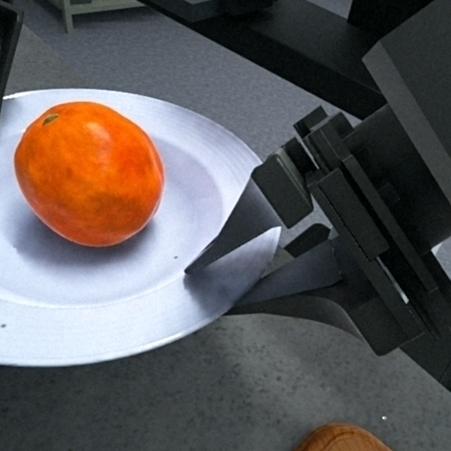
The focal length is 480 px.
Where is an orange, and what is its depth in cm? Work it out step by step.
Location: (70, 157)
Edges: (42, 220), (137, 125)
Apparent size = √((137 - 42)² + (220 - 125)²) = 134 px
Actual size ≈ 7.1 cm
Depth = focal length · actual size / apparent size = 480 · 7.1 / 134 = 25.4 cm
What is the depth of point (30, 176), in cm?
24.1
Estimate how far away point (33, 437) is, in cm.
29.1
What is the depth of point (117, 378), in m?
0.327
